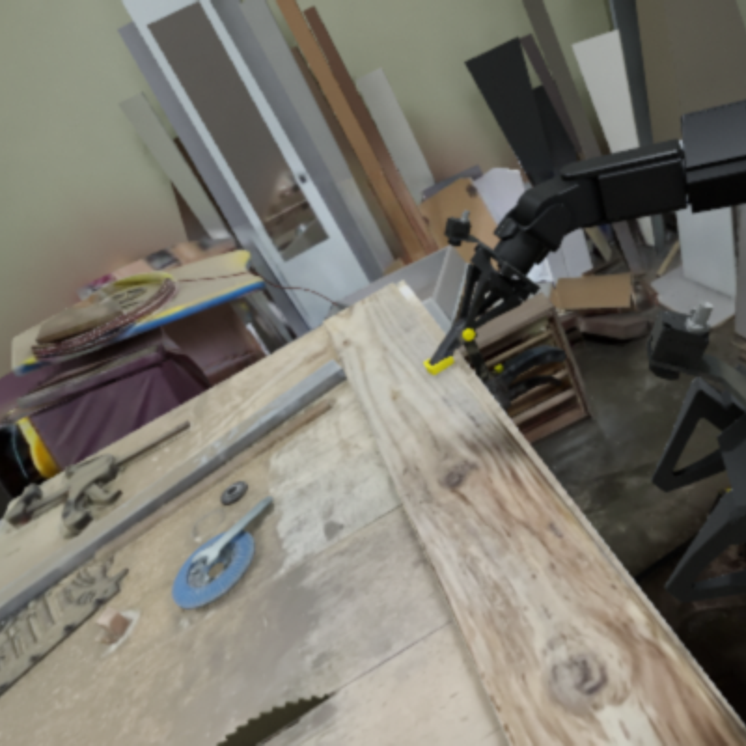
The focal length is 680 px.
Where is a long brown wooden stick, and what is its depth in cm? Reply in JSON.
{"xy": [301, 422], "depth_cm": 99.4}
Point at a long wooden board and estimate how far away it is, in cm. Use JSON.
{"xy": [491, 549], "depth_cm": 64.7}
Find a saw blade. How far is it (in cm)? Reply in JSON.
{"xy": [291, 709], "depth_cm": 60.6}
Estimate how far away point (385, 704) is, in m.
0.59
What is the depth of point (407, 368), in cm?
96.8
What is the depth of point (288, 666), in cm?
66.3
